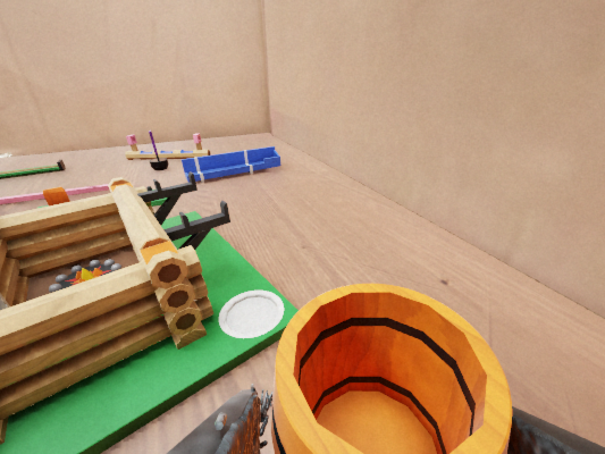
[request] how far apart point (598, 198) and the gutter seen at (249, 160)
Use cm.
[reply] About 51.5 cm.
[request] Checking: how far is point (505, 185) from my camera right now? Use cm.
[reply] 25.8 cm.
[request] Quick check: how far is point (261, 287) from point (164, 314)? Use cm.
[reply] Roughly 7.9 cm.
